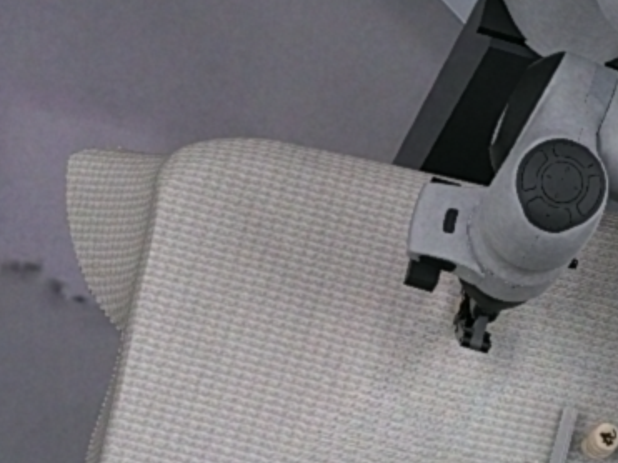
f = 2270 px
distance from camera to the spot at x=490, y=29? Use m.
2.11 meters.
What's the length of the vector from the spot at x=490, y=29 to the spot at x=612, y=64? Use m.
0.12 meters.
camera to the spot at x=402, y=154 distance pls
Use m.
2.73 meters.
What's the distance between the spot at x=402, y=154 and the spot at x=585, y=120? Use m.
1.00 meters.
